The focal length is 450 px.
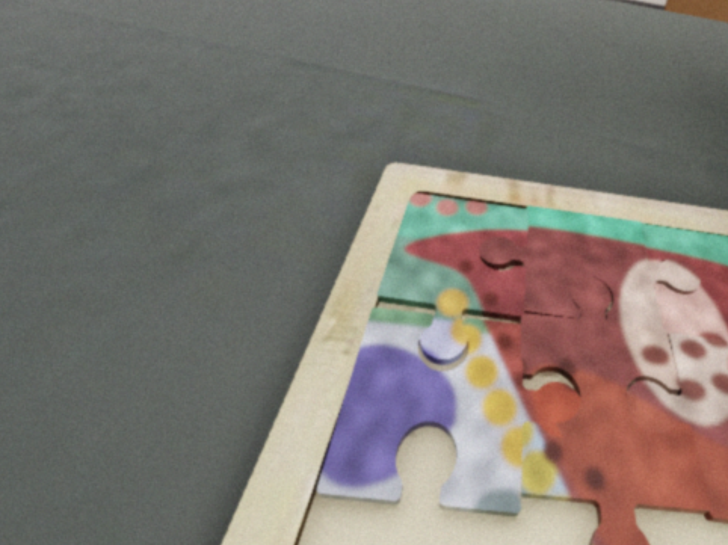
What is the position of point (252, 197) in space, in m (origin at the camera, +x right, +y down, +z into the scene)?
(-0.024, -0.022, 0.124)

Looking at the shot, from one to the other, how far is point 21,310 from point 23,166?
0.153 feet

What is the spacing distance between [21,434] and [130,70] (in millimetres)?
115

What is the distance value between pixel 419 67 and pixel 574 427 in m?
0.131

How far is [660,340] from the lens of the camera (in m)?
0.082

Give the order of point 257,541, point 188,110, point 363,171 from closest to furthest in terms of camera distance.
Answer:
point 257,541 → point 363,171 → point 188,110

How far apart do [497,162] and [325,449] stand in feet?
0.268

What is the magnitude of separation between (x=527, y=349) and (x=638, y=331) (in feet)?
0.076

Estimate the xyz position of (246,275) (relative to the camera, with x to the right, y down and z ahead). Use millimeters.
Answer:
(-21, -3, 110)

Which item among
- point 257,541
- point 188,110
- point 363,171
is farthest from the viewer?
point 188,110

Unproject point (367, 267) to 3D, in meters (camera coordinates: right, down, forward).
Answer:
(0.003, -0.003, 0.101)

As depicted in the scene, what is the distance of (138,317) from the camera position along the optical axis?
108 mm

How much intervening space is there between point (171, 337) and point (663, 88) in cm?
17.1

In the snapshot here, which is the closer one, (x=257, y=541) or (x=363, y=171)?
(x=257, y=541)

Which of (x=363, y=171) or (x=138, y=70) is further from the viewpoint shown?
(x=138, y=70)

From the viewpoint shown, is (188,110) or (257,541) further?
(188,110)

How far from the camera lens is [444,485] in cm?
7.7

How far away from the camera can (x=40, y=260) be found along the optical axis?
119 mm

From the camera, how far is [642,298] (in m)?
0.087

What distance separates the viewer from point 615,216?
10.0cm

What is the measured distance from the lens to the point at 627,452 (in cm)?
7.3

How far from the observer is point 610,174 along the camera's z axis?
11.5cm

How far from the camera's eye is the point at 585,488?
7.2 cm
